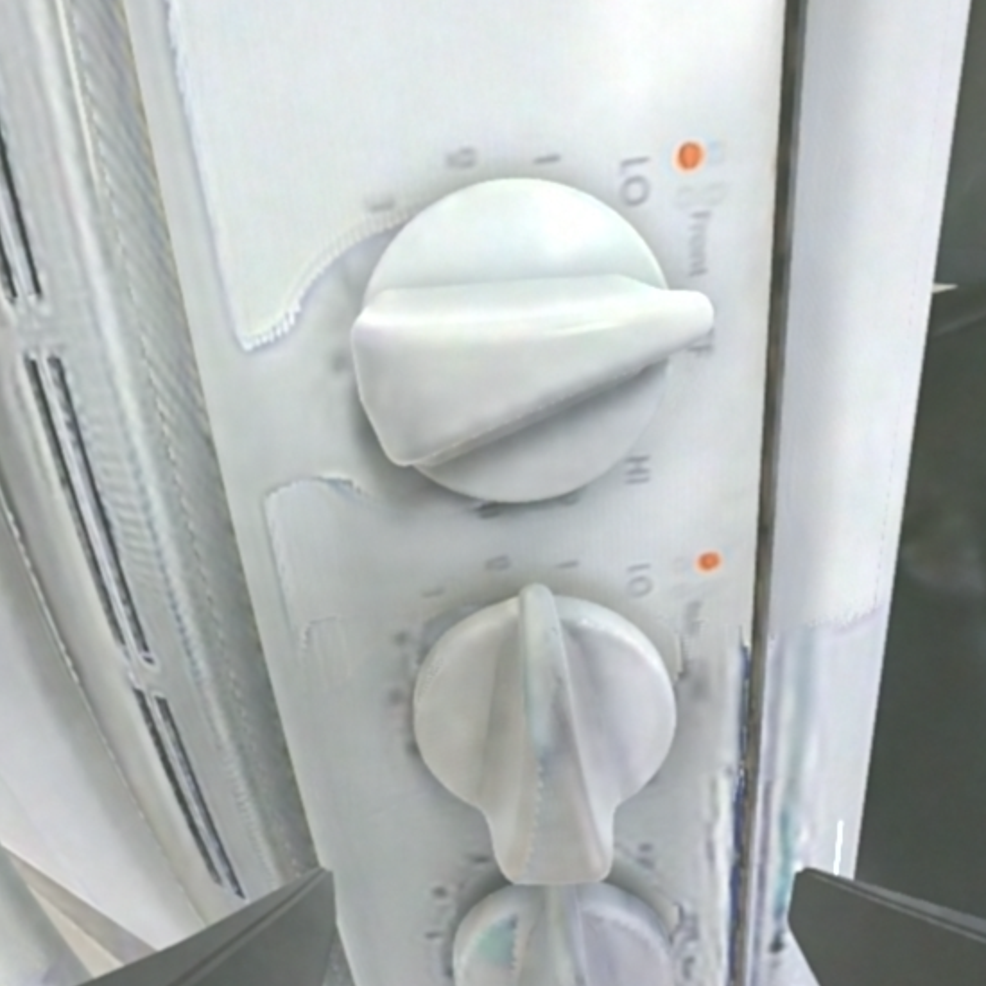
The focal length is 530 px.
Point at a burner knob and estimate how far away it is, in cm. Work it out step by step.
Position in the image: (506, 289)
Edge pixels: (430, 477), (602, 202)
Size in pixels = sqrt((602 - 430)^2 + (477 - 202)^2) = 324 px
Physical size: about 4.9 cm
Distance from the camera = focal length * physical size / size in pixels = 530 * 4.9 / 324 = 8.0 cm
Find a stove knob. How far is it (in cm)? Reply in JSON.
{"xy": [533, 759], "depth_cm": 8.0}
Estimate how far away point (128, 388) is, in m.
0.108
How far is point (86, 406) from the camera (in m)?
0.114
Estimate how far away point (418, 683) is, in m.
0.100
